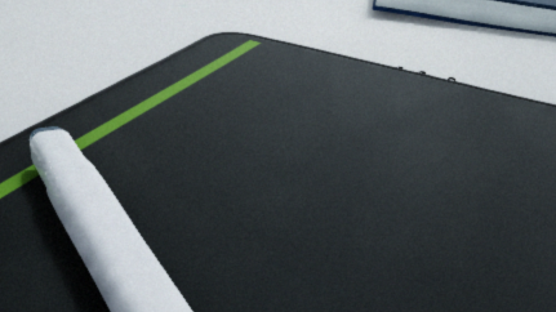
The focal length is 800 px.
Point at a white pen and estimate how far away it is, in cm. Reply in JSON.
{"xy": [141, 301], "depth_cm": 18.7}
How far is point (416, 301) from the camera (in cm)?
22.5
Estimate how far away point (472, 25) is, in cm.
47.2
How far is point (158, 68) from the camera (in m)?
0.359
